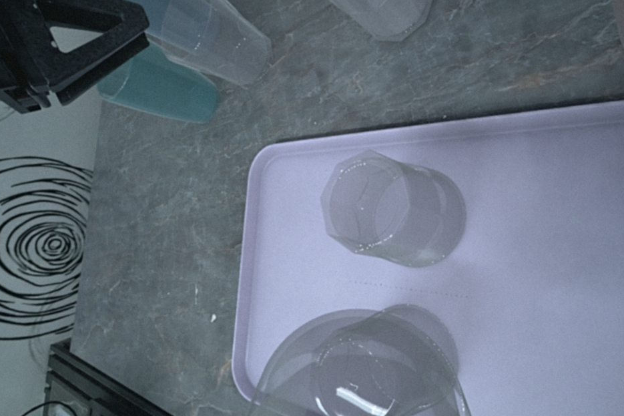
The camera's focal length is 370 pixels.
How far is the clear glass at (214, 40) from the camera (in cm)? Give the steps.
Real size ≈ 7.5 cm
Edge pixels: (189, 68), (239, 14)
Size in the image = sqrt((239 - 189)^2 + (68 - 14)^2) = 74 px
Depth = focal length * real size / size in the image = 370 * 7.5 / 74 = 37.5 cm
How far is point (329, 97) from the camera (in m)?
0.377
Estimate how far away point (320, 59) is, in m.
0.388
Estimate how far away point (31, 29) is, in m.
0.215
